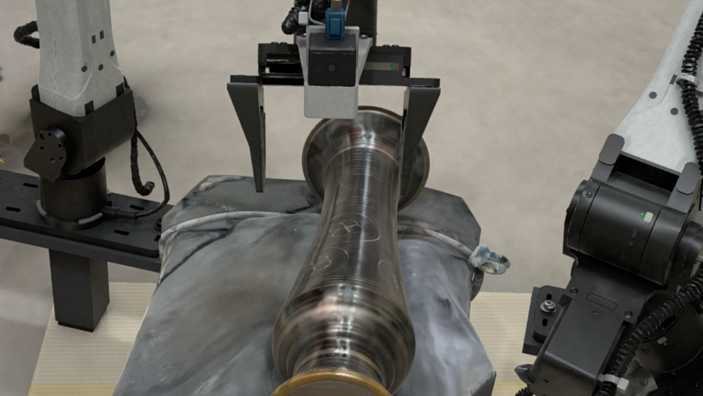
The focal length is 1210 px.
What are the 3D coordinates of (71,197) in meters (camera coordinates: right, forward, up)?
(-0.260, 1.121, 0.000)

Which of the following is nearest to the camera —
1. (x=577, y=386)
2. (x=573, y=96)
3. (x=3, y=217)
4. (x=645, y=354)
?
(x=577, y=386)

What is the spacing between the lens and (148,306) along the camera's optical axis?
3.099 ft

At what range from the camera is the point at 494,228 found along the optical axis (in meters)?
1.435

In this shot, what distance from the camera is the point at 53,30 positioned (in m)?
1.018

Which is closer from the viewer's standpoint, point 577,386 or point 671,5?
point 577,386

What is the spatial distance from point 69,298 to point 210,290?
343 mm

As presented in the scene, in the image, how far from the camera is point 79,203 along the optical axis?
112.8 centimetres

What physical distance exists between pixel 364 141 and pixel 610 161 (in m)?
0.261

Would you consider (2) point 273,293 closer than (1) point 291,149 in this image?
Yes

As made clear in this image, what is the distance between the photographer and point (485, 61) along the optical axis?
1.738 metres

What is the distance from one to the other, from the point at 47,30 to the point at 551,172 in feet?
2.401

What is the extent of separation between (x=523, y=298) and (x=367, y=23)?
60.1 cm

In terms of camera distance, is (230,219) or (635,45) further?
(635,45)

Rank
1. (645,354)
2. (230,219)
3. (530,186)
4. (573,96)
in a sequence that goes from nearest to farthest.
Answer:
(645,354)
(230,219)
(530,186)
(573,96)

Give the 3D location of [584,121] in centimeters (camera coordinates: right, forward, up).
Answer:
(31.6, 163.5, 10.4)

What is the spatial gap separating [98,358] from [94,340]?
0.086 feet

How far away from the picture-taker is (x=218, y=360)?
0.839m

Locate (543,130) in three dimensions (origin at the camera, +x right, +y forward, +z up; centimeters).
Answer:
(25.6, 161.0, 9.0)

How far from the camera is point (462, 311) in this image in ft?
3.123

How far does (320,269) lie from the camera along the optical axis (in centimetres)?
80.2

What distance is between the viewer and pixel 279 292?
2.928 ft

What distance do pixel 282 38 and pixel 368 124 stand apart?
0.782 m
